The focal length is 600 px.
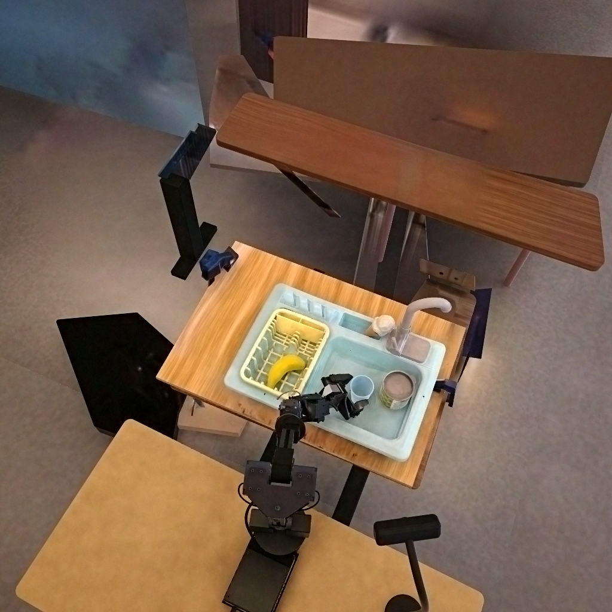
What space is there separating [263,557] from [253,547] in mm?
28

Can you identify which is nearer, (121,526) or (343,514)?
(121,526)

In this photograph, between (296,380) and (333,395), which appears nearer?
(333,395)

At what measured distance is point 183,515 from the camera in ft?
3.89

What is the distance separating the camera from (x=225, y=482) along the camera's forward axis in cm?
121.9

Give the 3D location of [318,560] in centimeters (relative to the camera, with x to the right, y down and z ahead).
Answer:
(2.4, 49.0, 115.0)

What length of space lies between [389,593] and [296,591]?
175mm

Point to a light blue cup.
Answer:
(360, 392)

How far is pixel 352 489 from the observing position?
181.5cm

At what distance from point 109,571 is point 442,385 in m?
0.75

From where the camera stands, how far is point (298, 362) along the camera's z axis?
125.1 centimetres

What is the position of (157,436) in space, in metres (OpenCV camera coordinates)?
(-0.313, 0.276, 1.262)

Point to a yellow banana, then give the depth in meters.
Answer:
[295,361], 1.249 meters

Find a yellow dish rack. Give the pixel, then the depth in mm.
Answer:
[302, 330], 1279 mm

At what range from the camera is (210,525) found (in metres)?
1.18

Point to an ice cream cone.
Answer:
(386, 326)

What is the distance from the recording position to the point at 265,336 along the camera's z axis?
1273mm

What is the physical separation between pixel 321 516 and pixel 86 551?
45.6cm

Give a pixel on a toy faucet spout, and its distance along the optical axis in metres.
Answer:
[425, 303], 1.124 metres

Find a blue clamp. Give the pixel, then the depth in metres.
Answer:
[217,262], 1.365 metres

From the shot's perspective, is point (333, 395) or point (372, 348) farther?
point (372, 348)

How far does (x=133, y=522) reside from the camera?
46.30 inches

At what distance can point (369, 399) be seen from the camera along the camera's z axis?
125.7cm
